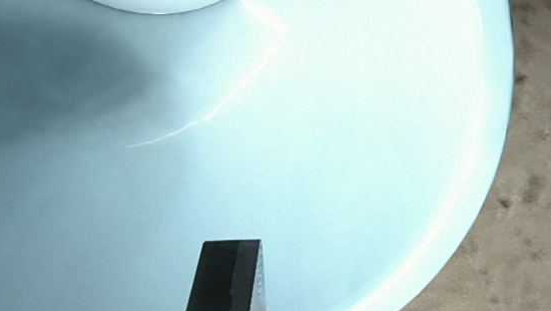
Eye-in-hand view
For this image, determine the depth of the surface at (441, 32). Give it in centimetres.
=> 25 centimetres
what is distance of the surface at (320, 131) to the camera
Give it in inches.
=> 12 inches
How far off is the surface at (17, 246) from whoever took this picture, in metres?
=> 0.31 metres
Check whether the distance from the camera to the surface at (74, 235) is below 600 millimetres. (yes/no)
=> yes
